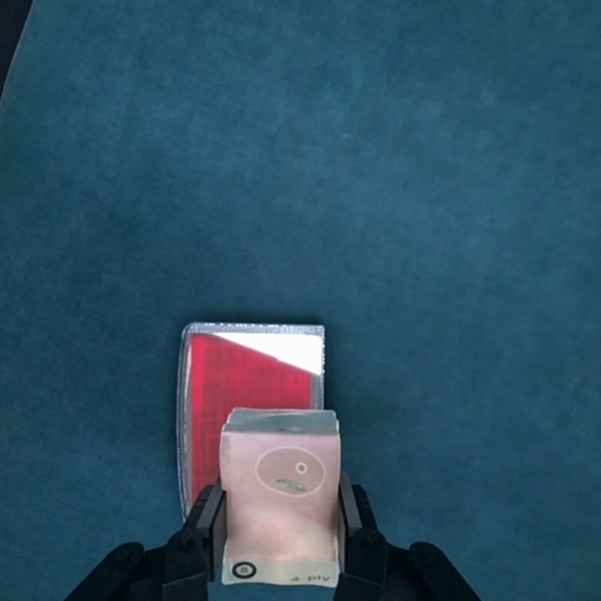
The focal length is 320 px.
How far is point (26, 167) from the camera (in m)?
0.193
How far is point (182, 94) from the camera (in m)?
0.186
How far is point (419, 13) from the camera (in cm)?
17.7
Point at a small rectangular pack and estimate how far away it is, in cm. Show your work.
Position in the image: (282, 495)
Endpoints: (227, 497), (338, 498)
Span in the image = √((338 - 227)² + (498 - 497)²) = 111 px
Actual span ≈ 4.9 cm
Distance from the camera = focal length · actual span / span in the image = 320 · 4.9 / 111 = 14.1 cm
